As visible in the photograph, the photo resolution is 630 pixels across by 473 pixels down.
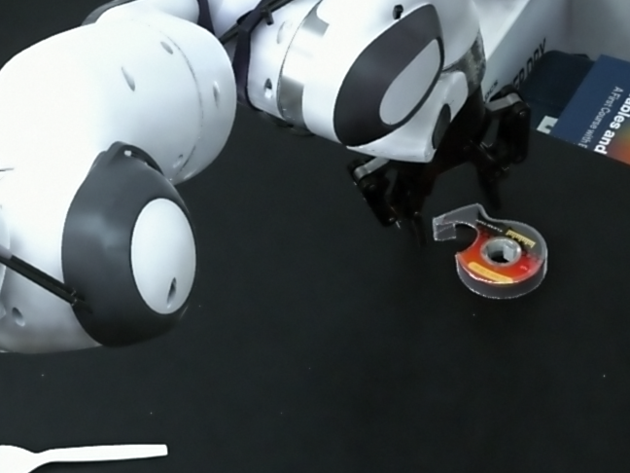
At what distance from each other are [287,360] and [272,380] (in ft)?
0.070

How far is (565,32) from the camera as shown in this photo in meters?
3.514

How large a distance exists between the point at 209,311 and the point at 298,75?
0.310m

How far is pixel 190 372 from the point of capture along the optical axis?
111.50 inches

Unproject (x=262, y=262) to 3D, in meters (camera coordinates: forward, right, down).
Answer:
(2.905, -0.039, 0.019)

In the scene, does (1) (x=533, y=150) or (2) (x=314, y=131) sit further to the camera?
(1) (x=533, y=150)

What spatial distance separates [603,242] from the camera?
2.907 metres

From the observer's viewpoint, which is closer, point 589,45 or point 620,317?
point 620,317

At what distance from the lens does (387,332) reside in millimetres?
2852

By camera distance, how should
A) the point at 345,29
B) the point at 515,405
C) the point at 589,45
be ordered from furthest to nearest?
1. the point at 589,45
2. the point at 515,405
3. the point at 345,29

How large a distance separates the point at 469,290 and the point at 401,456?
169 mm

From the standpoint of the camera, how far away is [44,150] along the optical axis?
7.667 ft

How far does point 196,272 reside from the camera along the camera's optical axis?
2.316 meters

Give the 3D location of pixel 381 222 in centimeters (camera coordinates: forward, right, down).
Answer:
(285.5, 4.9, -1.0)

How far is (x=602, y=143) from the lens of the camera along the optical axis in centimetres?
330.7

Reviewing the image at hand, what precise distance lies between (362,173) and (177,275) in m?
0.557

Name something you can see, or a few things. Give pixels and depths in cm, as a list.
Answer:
- white plastic spoon [17, 466]: 277.3 cm
- tape dispenser [531, 262]: 287.4 cm

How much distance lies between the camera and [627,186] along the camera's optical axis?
2946 mm
